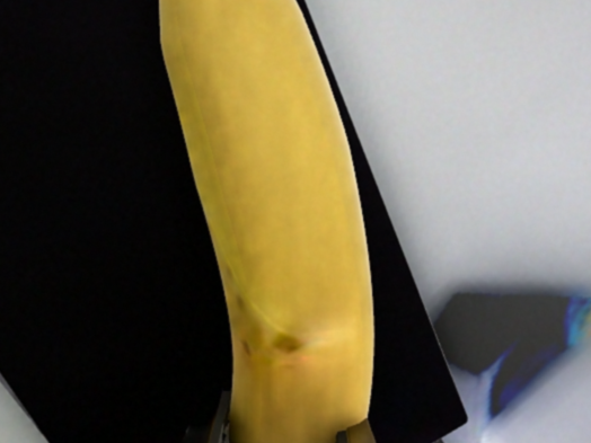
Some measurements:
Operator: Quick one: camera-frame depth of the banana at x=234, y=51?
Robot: 14.5 centimeters
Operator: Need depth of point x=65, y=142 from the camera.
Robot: 21.6 centimeters
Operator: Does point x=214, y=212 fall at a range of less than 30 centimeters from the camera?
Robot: Yes
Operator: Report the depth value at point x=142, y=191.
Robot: 22.3 centimeters
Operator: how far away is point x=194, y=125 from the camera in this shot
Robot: 15.5 centimeters
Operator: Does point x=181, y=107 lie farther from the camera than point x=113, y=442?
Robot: No
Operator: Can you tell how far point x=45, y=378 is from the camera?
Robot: 24.7 centimeters
